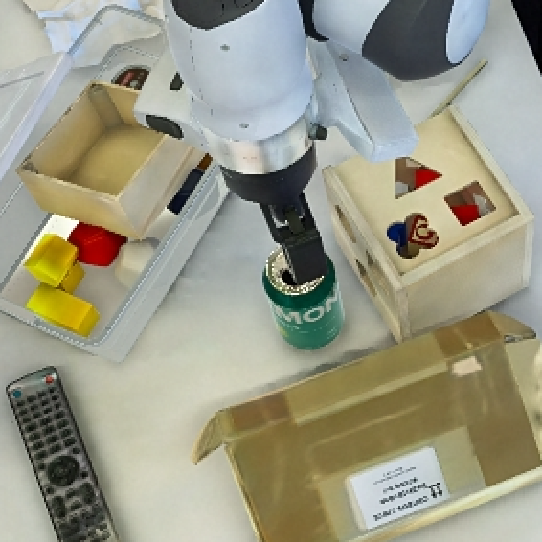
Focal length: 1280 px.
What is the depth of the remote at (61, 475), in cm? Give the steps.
Physical size ≈ 5.0 cm
Edge pixels: (38, 484), (91, 465)
Apparent size = sqrt((91 - 38)^2 + (484 - 465)^2) = 56 px
Depth = focal length * physical size / apparent size = 1280 * 5.0 / 56 = 114.3 cm
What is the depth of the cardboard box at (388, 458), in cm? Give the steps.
Physical size ≈ 15.8 cm
Edge pixels: (351, 362), (415, 528)
Apparent size = sqrt((415 - 351)^2 + (528 - 362)^2) = 178 px
Depth = focal length * physical size / apparent size = 1280 * 15.8 / 178 = 113.6 cm
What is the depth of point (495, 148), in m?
1.32
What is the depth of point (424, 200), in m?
1.15
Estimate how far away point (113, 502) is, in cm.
116.5
